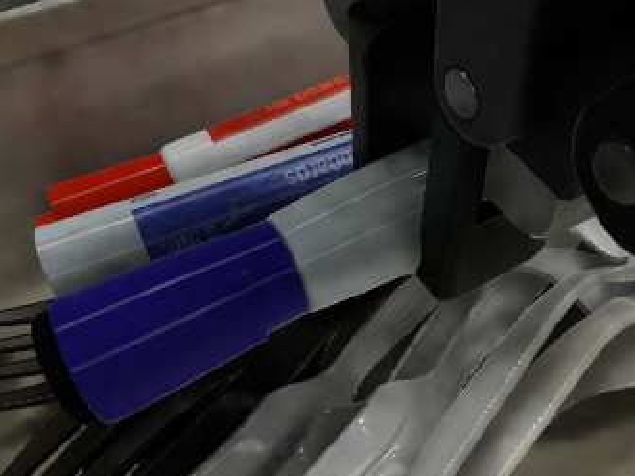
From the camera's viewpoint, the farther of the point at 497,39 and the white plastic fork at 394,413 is the white plastic fork at 394,413.
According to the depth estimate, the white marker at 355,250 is 8.4 centimeters from the camera.
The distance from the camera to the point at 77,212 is 12.6 centimeters.
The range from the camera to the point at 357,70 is 8.2 centimeters.
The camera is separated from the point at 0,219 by 14.6 centimeters.
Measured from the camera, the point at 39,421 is 12.8 centimeters away.
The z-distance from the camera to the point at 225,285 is 8.0 centimeters.
